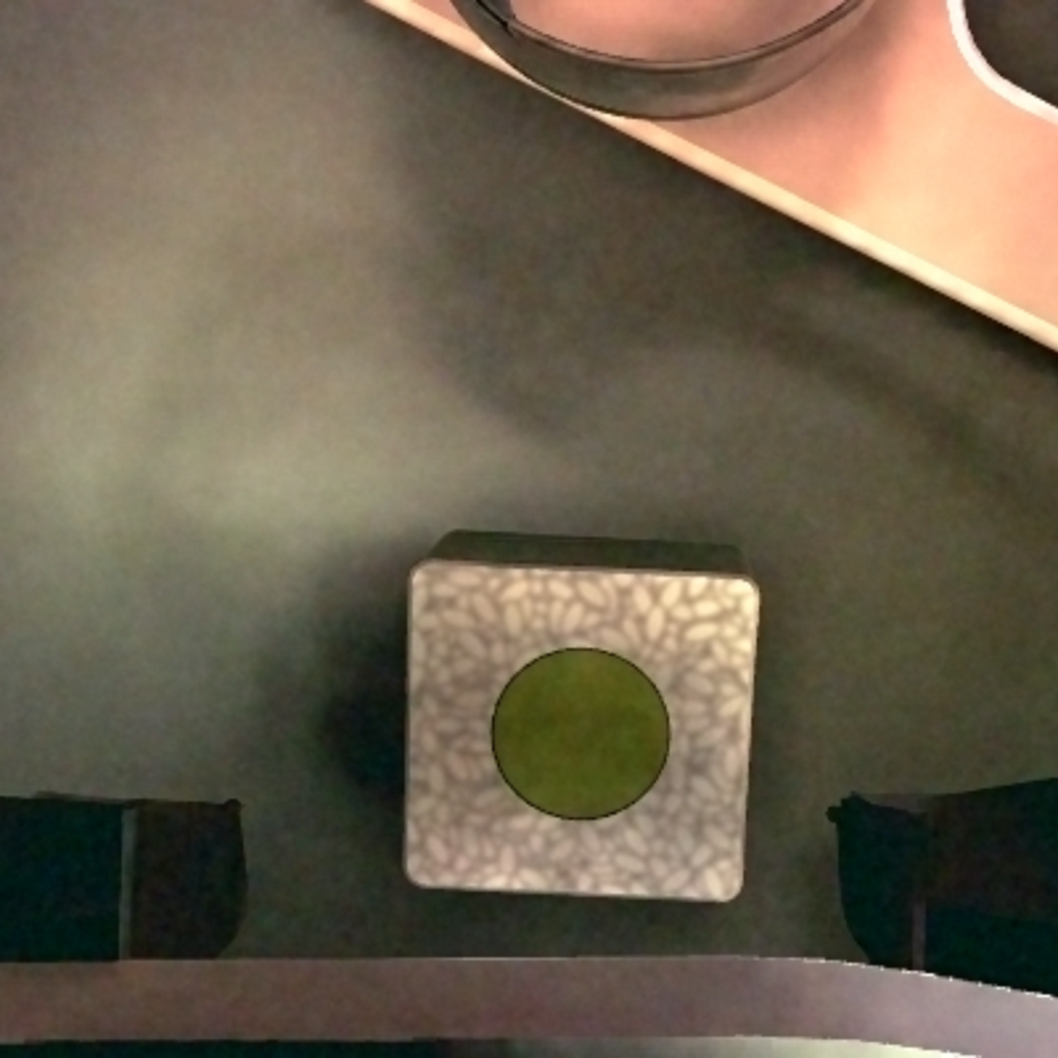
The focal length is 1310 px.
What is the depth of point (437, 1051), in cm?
2.4
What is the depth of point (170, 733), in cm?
16.4
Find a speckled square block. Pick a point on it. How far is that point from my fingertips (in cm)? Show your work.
Where the fingertips would meet: pixel (539, 834), depth ~ 14.5 cm
Speckled square block: pixel (633, 646), depth ~ 14.0 cm
Forward = object depth - fingertip depth = 14.0 - 14.5 = -0.5 cm
Right of the fingertips ~ 1.1 cm
Down from the fingertips ~ -2.1 cm
Total distance = sqrt(forward**2 + right**2 + down**2) = sqrt((-0.5)**2 + 1.1**2 + (-2.1)**2) = 2.4 cm
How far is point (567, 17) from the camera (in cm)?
14.4
